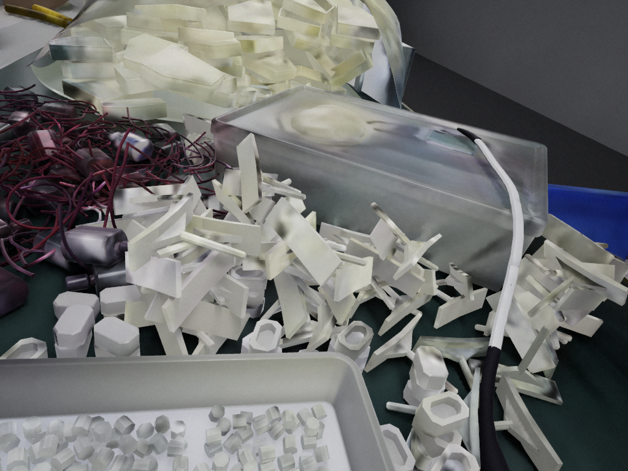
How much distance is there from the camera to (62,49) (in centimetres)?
32.9

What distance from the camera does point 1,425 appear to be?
110mm

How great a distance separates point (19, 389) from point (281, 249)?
0.272 ft

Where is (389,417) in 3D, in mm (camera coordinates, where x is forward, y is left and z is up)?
(144, -25, -61)

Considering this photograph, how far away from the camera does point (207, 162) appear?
0.282 metres

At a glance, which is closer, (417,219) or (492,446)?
(492,446)

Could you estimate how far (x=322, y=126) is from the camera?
0.249 m

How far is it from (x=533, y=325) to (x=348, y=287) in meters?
0.082

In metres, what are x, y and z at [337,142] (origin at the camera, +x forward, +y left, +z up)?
(0.241, -0.013, 0.052)

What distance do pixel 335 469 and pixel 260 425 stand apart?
0.081 ft

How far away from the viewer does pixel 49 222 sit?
20.3 centimetres

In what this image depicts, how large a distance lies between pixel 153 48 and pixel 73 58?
63mm

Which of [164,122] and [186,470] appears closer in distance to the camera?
[186,470]

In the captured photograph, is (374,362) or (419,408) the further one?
(374,362)

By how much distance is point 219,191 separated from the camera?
0.612 feet

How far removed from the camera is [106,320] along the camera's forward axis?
0.463 ft

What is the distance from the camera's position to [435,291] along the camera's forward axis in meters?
0.179
